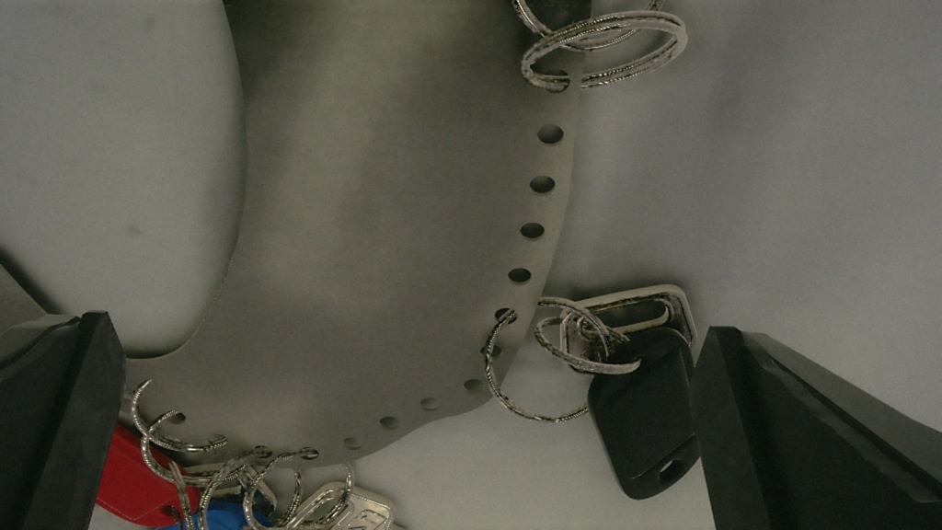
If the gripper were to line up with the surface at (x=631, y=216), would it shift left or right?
right
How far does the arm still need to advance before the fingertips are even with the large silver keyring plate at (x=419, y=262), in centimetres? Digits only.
2.8
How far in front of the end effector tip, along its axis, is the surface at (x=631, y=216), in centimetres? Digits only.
3.4
